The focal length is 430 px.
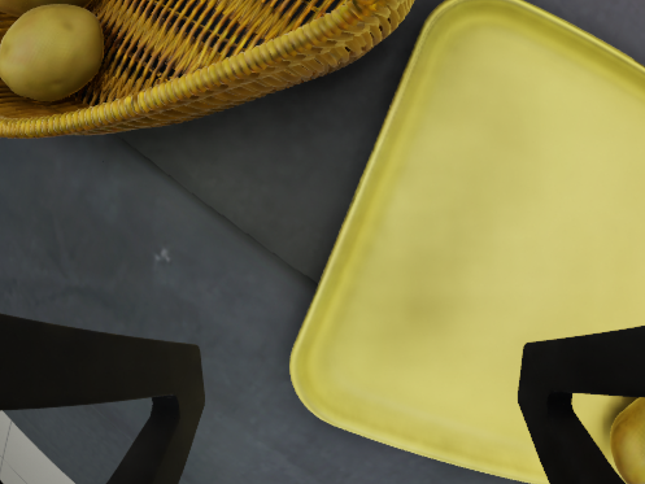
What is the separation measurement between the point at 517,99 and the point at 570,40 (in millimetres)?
39

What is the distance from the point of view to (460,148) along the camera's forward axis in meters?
0.179

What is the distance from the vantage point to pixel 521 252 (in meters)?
0.182

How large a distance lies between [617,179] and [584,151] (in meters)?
0.023

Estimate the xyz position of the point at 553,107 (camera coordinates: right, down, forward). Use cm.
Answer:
(10.5, -6.1, 16.8)

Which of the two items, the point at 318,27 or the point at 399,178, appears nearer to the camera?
the point at 318,27

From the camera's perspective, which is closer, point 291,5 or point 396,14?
point 396,14

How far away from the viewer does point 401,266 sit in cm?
19.3

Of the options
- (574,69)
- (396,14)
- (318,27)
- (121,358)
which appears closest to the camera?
(121,358)

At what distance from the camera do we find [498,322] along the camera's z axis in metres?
0.190

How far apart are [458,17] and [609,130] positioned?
0.089 meters

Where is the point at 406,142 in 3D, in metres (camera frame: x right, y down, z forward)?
(0.037, -0.044, 0.181)

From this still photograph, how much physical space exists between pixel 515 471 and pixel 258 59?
0.739 feet

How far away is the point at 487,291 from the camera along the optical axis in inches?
7.40

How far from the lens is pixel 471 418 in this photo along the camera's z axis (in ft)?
0.658

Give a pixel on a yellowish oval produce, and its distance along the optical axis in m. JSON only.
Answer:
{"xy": [36, 42], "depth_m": 0.152}

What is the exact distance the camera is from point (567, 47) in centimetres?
15.7

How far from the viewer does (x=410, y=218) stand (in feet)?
0.617
